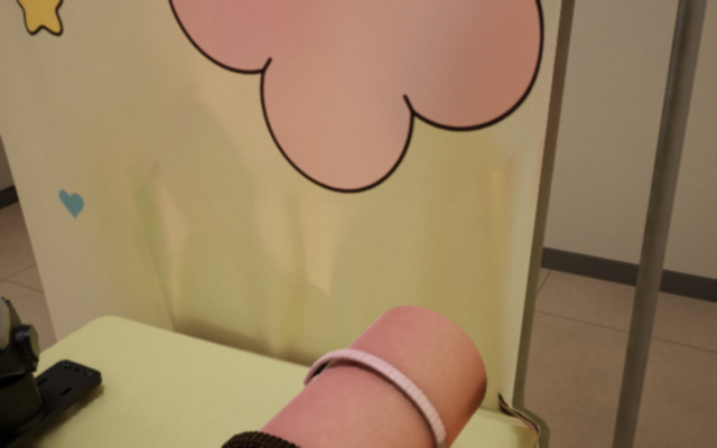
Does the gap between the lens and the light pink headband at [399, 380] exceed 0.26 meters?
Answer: yes
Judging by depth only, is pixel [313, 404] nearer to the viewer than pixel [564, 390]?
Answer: yes
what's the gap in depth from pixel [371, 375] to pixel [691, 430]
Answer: 1.249 meters more distance.
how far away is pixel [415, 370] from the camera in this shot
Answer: 0.553 meters from the camera.
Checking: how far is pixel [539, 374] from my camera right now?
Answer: Pixel [539, 374] sits about 2.012 meters away.
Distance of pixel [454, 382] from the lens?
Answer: It's roughly 0.569 meters from the lens.
